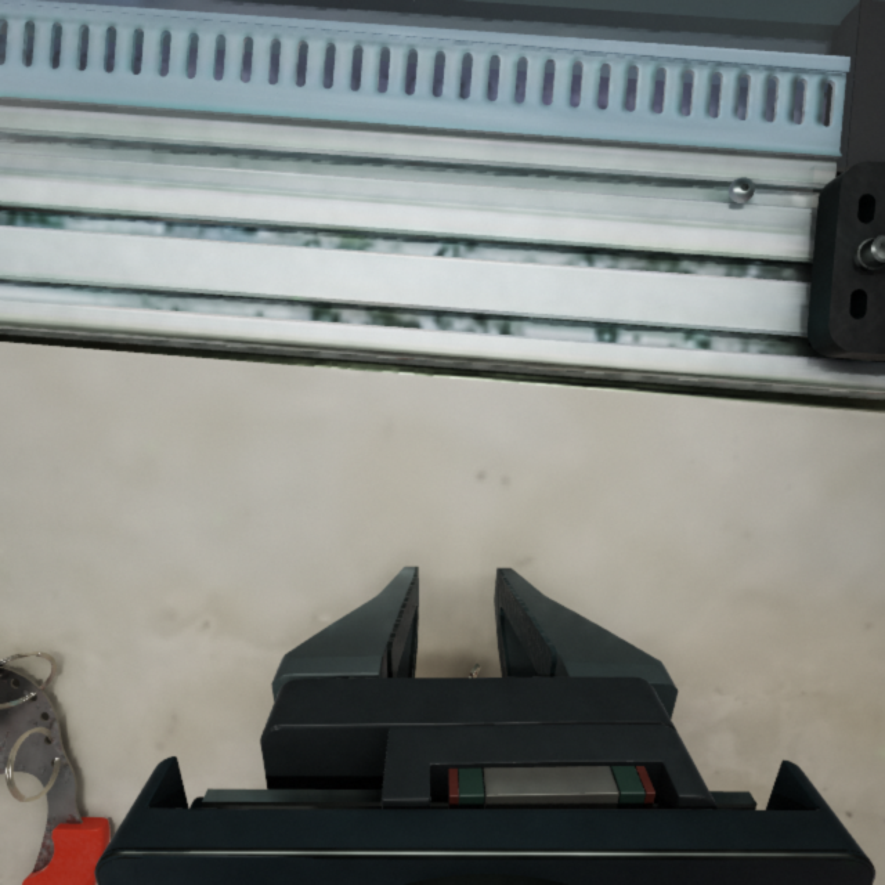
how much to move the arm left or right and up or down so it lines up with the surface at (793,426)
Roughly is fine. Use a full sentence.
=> Relative to where the gripper currently aims, the surface at (793,426) lies 14 cm right and 5 cm up.
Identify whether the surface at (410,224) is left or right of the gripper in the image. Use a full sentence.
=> The side of the gripper that the surface at (410,224) is on is the left.
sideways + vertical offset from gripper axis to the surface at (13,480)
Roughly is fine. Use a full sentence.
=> The gripper is lined up with the surface at (13,480) once it moves 18 cm left and 3 cm up.
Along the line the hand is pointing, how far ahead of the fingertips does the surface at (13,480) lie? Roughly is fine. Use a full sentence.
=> The approach depth from the fingertips to the surface at (13,480) is about 3 cm.
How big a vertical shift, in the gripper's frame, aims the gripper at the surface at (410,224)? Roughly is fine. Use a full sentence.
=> Aligning the fingers with the surface at (410,224), as seen in the wrist camera, takes a vertical move of 13 cm up.
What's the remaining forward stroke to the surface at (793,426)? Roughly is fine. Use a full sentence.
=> Along the gripper's pointing direction, the surface at (793,426) lies ahead of the fingertips by 4 cm.
